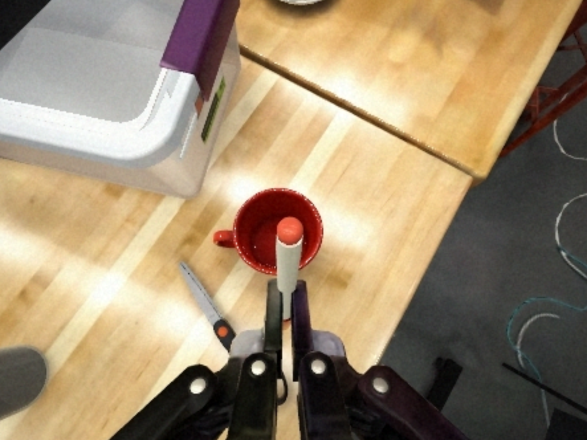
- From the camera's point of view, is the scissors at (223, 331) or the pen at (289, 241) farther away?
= scissors
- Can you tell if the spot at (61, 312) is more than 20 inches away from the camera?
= nope
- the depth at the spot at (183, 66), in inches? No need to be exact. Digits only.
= 8
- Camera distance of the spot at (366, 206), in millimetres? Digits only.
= 358
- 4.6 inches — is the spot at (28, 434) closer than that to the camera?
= nope
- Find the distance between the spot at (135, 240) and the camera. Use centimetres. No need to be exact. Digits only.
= 33
